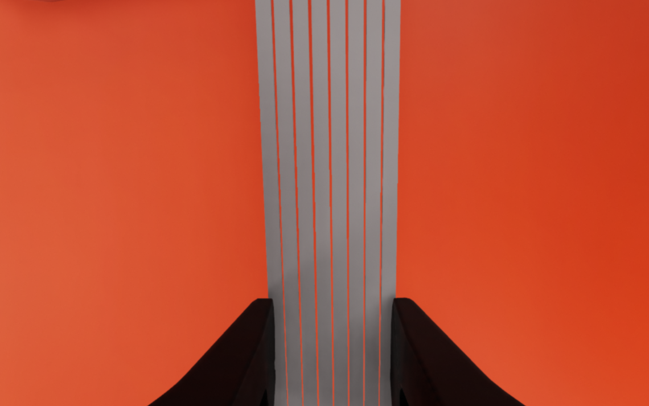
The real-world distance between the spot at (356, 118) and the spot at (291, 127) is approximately one centimetre.
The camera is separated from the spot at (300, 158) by ten centimetres.
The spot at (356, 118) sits ten centimetres from the camera.
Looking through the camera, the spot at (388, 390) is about eleven centimetres away.
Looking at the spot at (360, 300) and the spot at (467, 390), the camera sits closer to the spot at (467, 390).
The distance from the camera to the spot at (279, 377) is eleven centimetres.
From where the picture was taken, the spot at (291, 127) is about ten centimetres away.
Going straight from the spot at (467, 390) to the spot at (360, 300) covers four centimetres.
